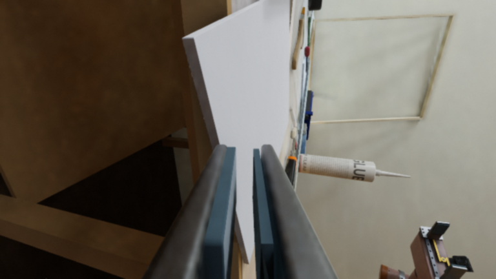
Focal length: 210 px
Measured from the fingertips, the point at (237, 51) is 0.059 meters away.
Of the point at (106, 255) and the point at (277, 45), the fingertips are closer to the point at (277, 45).
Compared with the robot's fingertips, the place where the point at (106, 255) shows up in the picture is lower.
